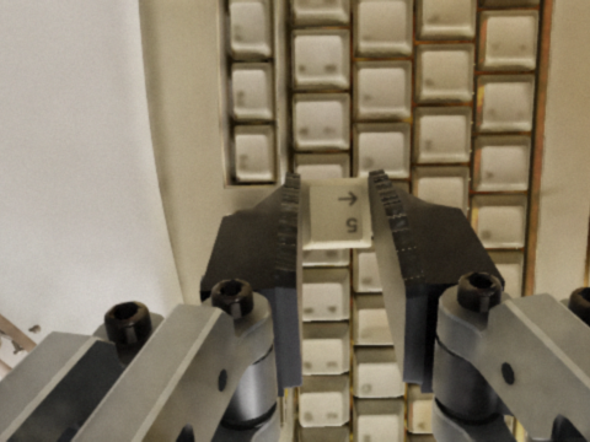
Is the point at column 391, row 296 or the beige cord located at column 20, row 340 the nearer one?
Answer: The point at column 391, row 296, by the look of it.
What's the distance from my viewpoint to the point at column 309, row 210? A rough figure will do.
Answer: Looks like 0.13 metres.
Is the distance from the camera to the point at column 482, row 138 greater than the distance to the point at column 282, row 317?
Answer: Yes
